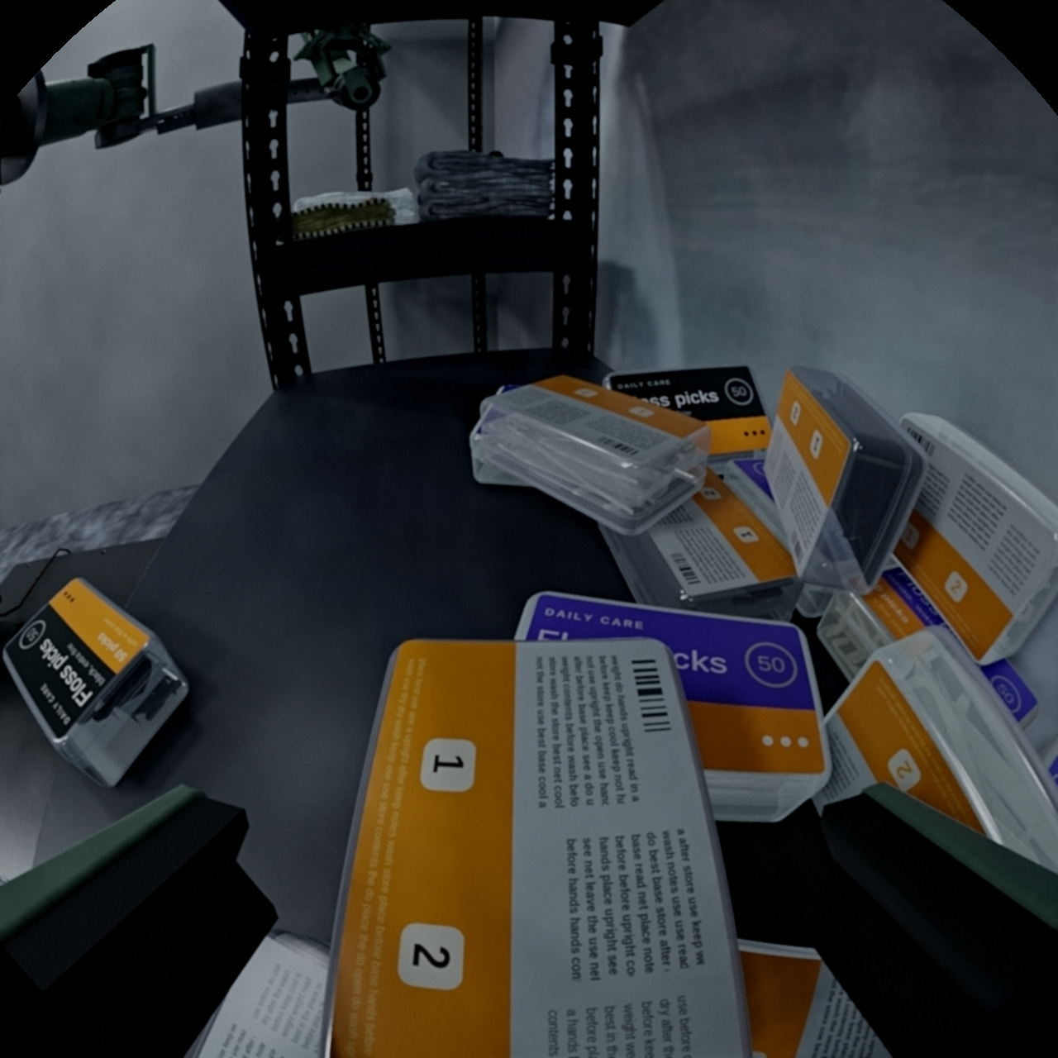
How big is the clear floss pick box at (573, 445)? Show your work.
Physical size ≈ 9.6 cm
Edges: (480, 412), (698, 490)
Size in pixels = sqrt((698 - 480)^2 + (490 - 412)^2) = 232 px
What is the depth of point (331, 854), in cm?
9.5
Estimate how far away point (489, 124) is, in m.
1.004
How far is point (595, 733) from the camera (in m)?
0.068
